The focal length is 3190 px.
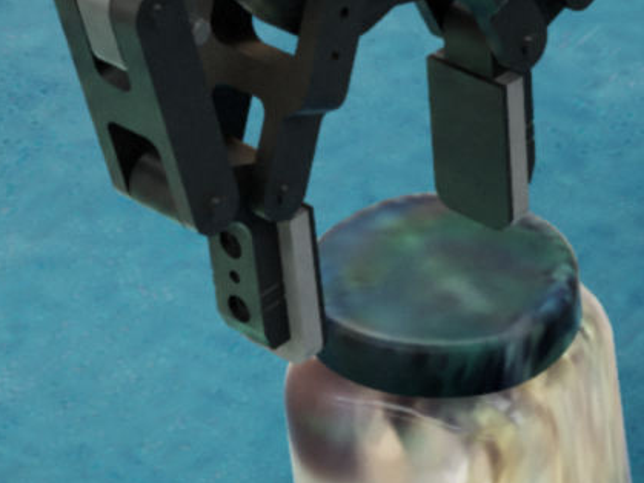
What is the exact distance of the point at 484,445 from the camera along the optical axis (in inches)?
29.26

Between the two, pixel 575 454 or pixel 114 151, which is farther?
pixel 575 454

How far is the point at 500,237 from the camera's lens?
2.524 ft

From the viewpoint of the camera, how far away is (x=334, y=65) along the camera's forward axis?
24.44 inches

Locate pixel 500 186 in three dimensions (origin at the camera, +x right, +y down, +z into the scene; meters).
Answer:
(0.038, -0.012, 0.687)

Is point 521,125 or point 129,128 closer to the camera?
point 129,128

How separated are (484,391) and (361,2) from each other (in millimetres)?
151

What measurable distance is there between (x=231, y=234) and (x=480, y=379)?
115 mm

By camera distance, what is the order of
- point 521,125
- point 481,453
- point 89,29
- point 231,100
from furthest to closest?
point 481,453
point 521,125
point 231,100
point 89,29

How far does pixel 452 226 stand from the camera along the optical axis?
77.4cm

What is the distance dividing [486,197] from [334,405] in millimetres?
86

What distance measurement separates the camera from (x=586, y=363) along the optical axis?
2.510ft

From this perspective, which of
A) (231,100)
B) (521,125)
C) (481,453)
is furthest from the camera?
(481,453)

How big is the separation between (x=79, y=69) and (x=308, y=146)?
50mm

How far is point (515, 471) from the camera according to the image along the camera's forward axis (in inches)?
29.37

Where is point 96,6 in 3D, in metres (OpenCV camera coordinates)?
(-0.042, -0.043, 0.591)

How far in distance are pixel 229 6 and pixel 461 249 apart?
0.148 meters

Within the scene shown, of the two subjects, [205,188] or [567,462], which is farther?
[567,462]

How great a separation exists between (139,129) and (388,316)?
0.503 feet

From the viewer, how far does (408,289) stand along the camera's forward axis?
75.5cm

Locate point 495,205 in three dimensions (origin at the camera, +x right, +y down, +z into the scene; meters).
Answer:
(0.038, -0.008, 0.691)

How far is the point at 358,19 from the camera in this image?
2.038 ft

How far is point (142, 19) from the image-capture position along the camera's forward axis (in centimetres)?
58.5
